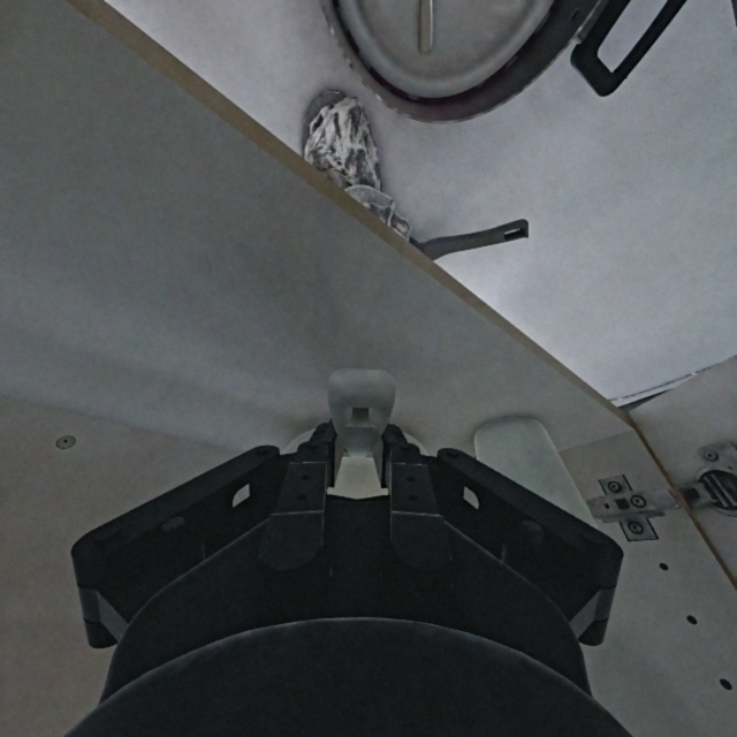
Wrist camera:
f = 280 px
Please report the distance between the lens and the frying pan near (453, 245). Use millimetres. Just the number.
433
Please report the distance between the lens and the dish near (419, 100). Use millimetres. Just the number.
320
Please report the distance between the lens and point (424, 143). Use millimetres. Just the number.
373
